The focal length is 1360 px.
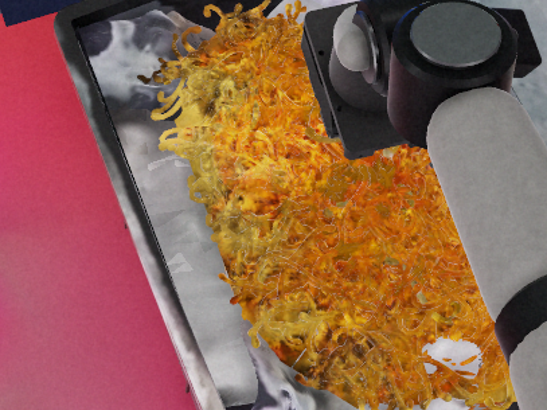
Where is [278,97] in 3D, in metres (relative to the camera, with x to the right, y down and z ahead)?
(0.004, -0.079, 1.002)

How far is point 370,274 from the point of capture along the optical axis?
37.55 inches

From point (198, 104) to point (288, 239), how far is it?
0.128m

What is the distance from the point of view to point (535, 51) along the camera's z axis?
87.5 cm

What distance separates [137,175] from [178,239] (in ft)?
0.205

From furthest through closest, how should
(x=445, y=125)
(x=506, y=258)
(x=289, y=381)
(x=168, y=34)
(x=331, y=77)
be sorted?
(x=168, y=34)
(x=289, y=381)
(x=331, y=77)
(x=445, y=125)
(x=506, y=258)

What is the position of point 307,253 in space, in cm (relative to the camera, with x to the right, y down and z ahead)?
(2.4, 3.4, 96.6)

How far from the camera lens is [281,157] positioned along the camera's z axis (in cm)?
98.6

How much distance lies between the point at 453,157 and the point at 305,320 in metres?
0.307

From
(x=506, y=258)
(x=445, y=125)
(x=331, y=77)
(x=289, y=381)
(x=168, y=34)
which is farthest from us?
(x=168, y=34)

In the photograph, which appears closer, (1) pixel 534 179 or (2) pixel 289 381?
(1) pixel 534 179

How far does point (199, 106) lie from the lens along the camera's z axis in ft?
3.307

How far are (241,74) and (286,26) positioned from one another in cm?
5.7

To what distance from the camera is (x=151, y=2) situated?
1002 mm

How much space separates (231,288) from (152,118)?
137 mm

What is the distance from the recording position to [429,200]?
981mm

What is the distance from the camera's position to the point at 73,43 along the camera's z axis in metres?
0.971

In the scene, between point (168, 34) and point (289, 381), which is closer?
point (289, 381)

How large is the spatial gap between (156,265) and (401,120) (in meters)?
0.262

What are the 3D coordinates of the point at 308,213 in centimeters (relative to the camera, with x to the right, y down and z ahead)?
(2.5, 0.6, 96.8)

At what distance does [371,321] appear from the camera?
3.093 feet

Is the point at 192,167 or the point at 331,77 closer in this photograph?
the point at 331,77

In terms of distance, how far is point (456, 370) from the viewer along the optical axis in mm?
945
